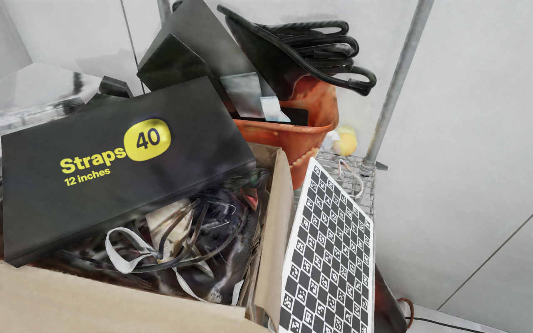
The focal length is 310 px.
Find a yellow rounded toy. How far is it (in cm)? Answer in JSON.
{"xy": [344, 135], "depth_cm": 75.8}
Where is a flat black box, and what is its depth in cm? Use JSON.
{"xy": [105, 188], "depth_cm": 33.3}
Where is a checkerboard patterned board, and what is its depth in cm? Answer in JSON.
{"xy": [332, 244], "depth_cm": 48.7}
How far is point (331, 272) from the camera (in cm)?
45.7
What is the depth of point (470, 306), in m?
1.144
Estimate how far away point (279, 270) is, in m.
0.358
